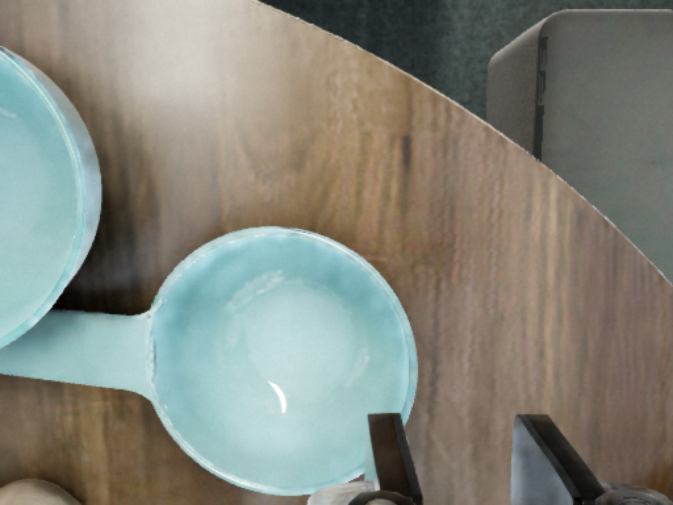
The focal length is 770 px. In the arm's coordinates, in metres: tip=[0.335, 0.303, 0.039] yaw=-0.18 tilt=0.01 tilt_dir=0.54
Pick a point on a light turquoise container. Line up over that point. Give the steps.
Light turquoise container: at (226, 364)
Where the gripper would land: (417, 371)
Error right in the picture ≈ -0.059 m
Error up in the picture ≈ -0.012 m
Picture right, in the arm's axes = (cos(yaw), sin(yaw)) = (cos(-0.18), sin(-0.18)) = (0.984, -0.179)
Picture up, in the arm's axes = (-sin(yaw), cos(yaw)) = (0.179, 0.984)
Move = error right * picture right + error up * picture up = -0.059 * (0.984, -0.179) + (-0.012) * (0.179, 0.984) = (-0.060, -0.001) m
New position = tip + move = (0.335, 0.303) + (-0.060, -0.001) = (0.275, 0.302) m
Distance to move = sqrt((-0.060)^2 + (-0.001)^2) = 0.060 m
Lined up before moving (within 0.02 m)? 0.060 >= 0.02, so no
